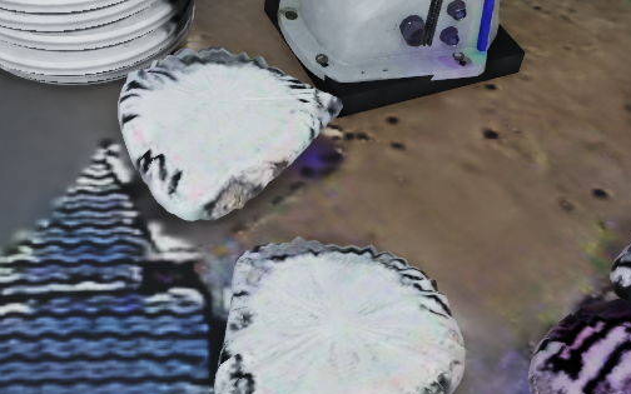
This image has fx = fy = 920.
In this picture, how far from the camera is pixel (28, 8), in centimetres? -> 73.5
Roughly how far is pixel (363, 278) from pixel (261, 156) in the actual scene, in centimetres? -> 14.2
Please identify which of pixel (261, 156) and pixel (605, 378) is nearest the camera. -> pixel (605, 378)
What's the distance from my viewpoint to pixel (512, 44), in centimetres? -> 91.2
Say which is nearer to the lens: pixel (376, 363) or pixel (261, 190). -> pixel (376, 363)
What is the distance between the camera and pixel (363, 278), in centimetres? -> 67.5
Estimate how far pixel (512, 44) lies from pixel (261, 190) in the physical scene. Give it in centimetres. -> 32.2
